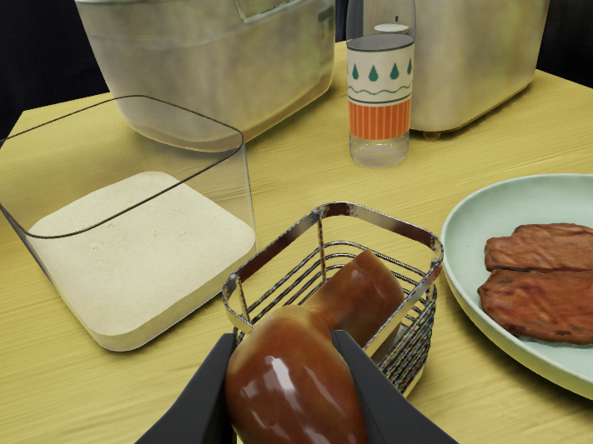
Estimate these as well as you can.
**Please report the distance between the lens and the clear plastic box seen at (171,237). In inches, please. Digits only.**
10.9

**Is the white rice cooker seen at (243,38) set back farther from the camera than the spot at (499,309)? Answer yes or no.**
yes

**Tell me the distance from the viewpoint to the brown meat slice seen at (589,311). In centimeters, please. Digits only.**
28.3

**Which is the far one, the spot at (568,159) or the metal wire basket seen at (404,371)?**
spot at (568,159)

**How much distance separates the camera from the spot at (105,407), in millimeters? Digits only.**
273

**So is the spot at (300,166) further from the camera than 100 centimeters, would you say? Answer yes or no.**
no

